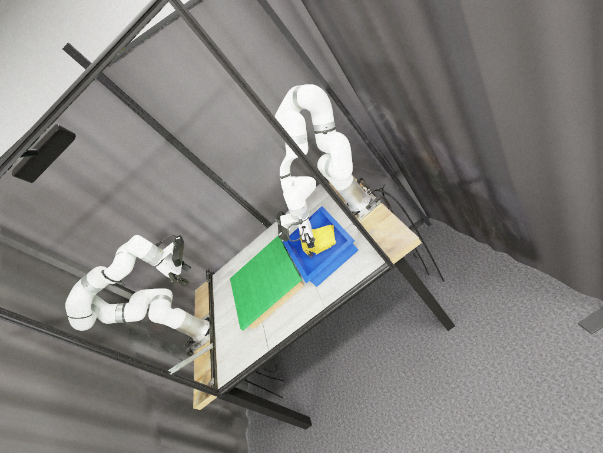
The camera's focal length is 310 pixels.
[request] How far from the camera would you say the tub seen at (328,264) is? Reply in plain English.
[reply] Maybe 1.31 m.
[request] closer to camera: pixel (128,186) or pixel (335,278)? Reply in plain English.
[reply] Should be pixel (335,278).
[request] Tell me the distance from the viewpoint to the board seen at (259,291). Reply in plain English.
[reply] Roughly 1.45 m from the viewpoint.
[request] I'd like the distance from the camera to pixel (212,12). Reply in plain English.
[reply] Roughly 1.31 m from the viewpoint.
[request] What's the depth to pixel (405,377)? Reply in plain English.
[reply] About 1.67 m from the camera.
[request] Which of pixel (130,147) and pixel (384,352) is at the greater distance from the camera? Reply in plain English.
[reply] Pixel (384,352) is further.
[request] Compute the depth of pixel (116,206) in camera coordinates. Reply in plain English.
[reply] Roughly 1.62 m.
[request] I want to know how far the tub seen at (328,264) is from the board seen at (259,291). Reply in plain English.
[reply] Around 0.38 m.
